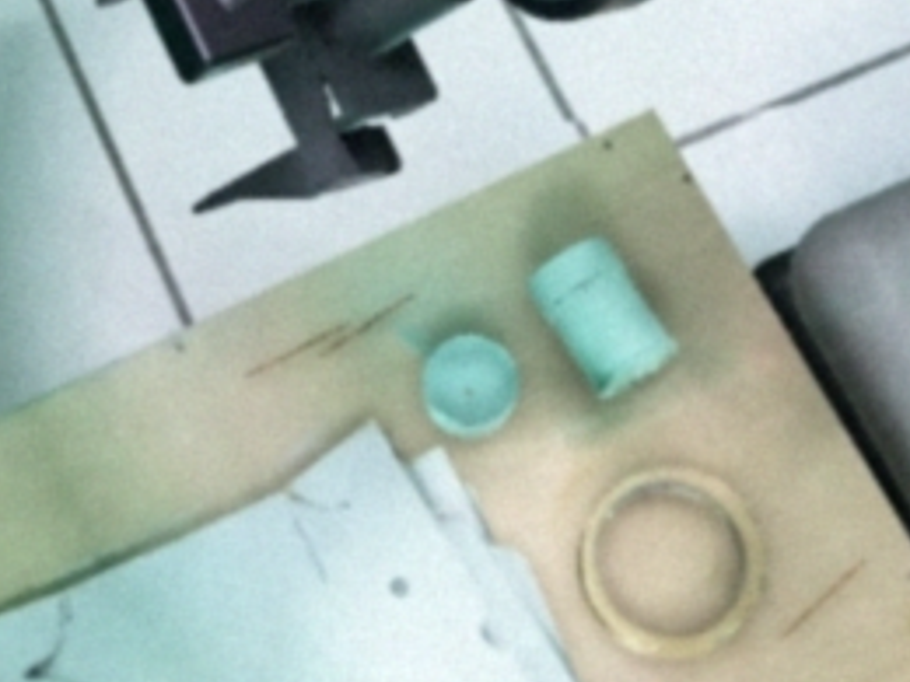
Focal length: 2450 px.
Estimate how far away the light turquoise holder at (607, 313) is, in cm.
126.6
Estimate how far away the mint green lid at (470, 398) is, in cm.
132.1
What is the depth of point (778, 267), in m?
1.488
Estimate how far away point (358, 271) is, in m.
1.297
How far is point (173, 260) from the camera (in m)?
1.602
